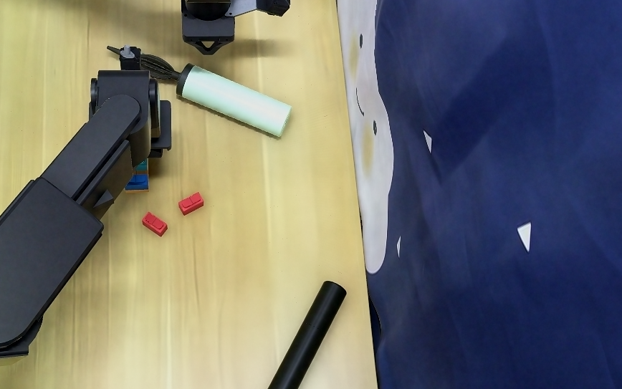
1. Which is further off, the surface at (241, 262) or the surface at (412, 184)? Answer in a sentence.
My answer is the surface at (241, 262).
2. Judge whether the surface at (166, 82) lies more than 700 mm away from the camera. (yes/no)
yes
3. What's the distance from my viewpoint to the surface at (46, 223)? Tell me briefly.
Roughly 750 mm.
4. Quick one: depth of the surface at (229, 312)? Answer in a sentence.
The camera is 1073 mm from the surface at (229, 312).
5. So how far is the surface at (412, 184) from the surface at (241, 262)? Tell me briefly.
Looks like 315 mm.
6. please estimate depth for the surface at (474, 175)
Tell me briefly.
Around 699 mm.
